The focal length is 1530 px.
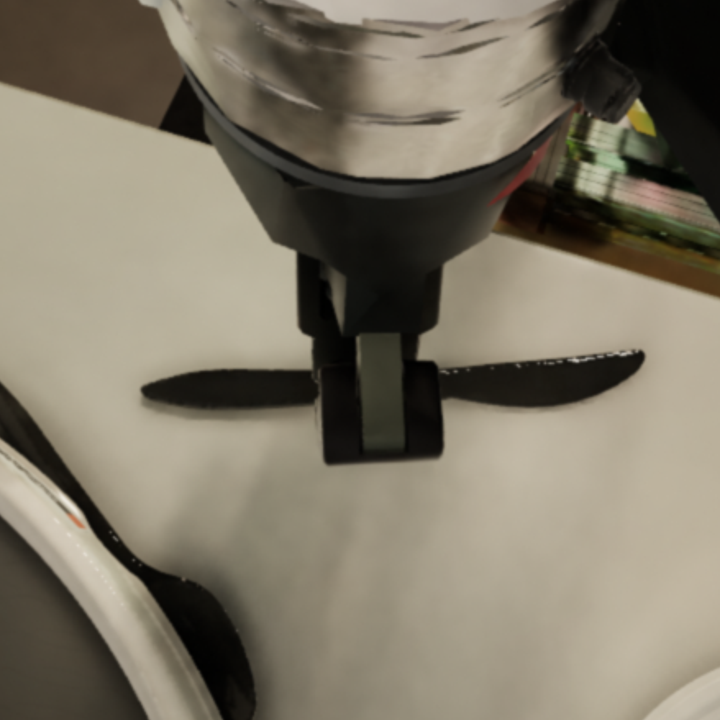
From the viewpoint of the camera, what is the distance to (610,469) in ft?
1.580

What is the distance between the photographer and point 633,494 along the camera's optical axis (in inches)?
18.85

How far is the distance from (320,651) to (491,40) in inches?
10.53

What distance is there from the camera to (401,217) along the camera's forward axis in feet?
0.993

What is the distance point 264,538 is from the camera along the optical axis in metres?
0.470

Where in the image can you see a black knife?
[584, 378]

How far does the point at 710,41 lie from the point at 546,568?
229mm

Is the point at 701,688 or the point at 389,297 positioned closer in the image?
the point at 389,297

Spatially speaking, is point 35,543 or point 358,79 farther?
point 35,543

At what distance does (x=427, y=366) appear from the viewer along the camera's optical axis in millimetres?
342

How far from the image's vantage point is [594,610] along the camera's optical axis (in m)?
0.465

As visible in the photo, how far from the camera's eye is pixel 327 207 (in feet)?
0.978

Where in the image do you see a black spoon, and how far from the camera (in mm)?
(204, 635), 455 mm

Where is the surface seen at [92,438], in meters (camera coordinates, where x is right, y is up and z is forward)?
(-0.084, -0.025, 0.480)

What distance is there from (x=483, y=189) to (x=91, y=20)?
1326 mm

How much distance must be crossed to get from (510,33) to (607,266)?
28.5cm

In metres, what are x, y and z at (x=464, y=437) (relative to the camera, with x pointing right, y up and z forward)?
(0.033, -0.024, 0.484)

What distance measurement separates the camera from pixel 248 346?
0.493m

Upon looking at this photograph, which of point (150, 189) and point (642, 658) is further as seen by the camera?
point (150, 189)
